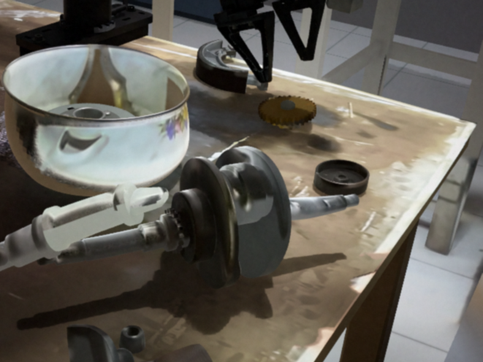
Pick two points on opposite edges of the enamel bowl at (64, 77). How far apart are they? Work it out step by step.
True span: about 16.6 cm
Edge pixels: (5, 120), (188, 120)
Span in the image = 188 - 5 = 183 px
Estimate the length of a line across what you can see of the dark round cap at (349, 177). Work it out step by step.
True span: about 5.2 cm
Edge pixels: (314, 176), (368, 179)
Span in the image = sqrt((368 - 314)^2 + (179 - 176)^2) = 54 px
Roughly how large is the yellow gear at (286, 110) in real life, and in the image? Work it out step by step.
True span: about 6.5 cm
Edge pixels: (258, 107), (315, 115)
Span in the image = sqrt((315 - 258)^2 + (115 - 107)^2) = 58 px
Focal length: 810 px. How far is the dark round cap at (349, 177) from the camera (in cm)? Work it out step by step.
Depth = focal length * true span / span in the image = 810 * 5.2 / 54 = 78.0 cm
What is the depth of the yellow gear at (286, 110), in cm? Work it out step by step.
Depth = focal length * true span / span in the image = 810 * 6.5 / 58 = 90.8 cm
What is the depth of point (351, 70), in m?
2.37
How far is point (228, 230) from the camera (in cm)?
57.6
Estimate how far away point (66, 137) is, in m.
0.69
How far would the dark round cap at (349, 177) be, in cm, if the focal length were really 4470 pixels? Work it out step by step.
Depth = focal length * true span / span in the image = 4470 * 5.2 / 54 = 430.4 cm
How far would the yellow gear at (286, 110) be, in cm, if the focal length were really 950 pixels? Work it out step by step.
Depth = focal length * true span / span in the image = 950 * 6.5 / 58 = 106.5 cm
